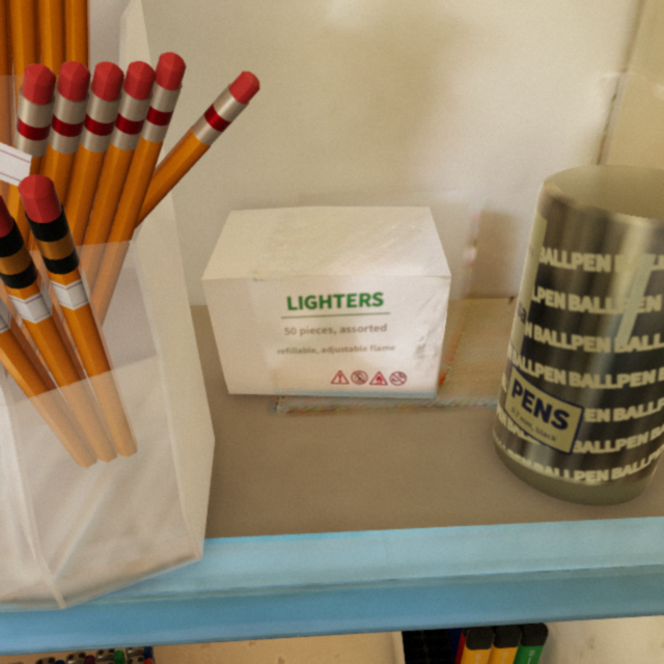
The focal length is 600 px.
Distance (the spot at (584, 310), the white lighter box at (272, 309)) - 16.9 centimetres.
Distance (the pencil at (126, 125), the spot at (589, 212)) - 18.4 centimetres.
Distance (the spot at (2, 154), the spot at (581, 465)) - 27.6 centimetres.
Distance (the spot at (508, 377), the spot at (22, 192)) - 25.1 centimetres.
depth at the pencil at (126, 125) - 15.5 centimetres.
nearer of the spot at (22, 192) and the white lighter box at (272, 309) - The spot at (22, 192).
